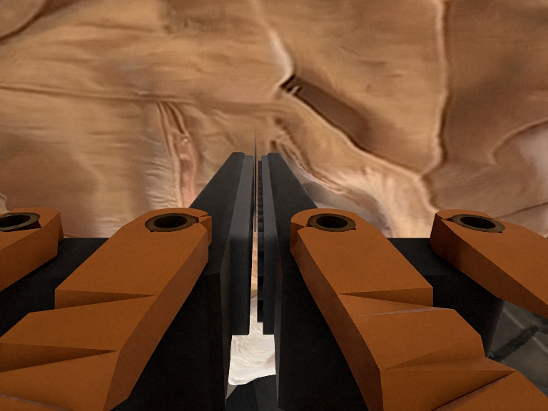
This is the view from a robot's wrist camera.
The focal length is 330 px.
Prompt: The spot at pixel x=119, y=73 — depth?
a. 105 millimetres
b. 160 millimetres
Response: a.

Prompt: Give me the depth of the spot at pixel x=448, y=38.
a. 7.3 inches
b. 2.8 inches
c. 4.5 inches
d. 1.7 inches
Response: c.

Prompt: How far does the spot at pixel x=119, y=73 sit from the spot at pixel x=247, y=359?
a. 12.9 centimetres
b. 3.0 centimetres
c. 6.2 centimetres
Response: a.

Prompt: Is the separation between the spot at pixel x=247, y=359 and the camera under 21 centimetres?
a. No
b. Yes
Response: b.

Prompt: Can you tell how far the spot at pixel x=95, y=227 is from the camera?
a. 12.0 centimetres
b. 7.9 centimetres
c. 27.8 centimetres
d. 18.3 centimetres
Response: a.

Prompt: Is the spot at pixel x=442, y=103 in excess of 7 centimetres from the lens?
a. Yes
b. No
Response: a.

